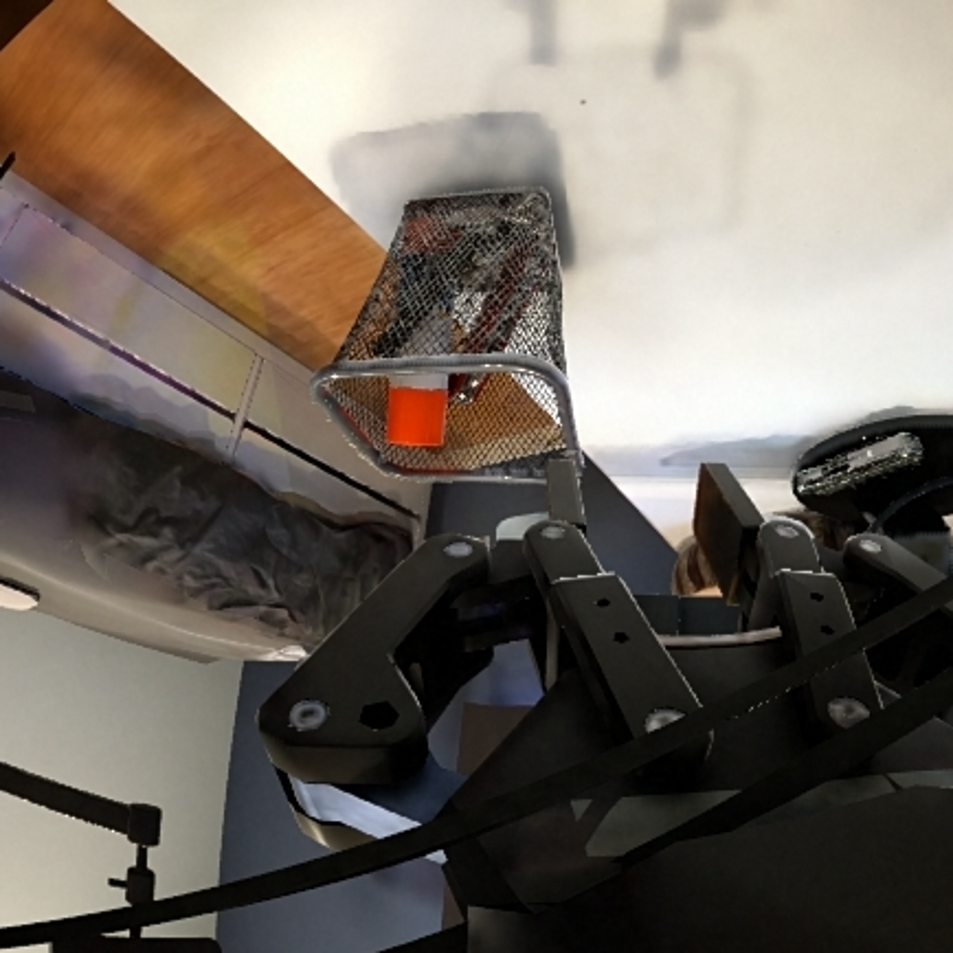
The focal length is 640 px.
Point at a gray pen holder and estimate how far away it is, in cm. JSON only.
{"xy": [334, 370], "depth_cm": 21.4}
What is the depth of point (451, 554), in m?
0.118
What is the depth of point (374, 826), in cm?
8.2
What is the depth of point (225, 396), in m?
1.507
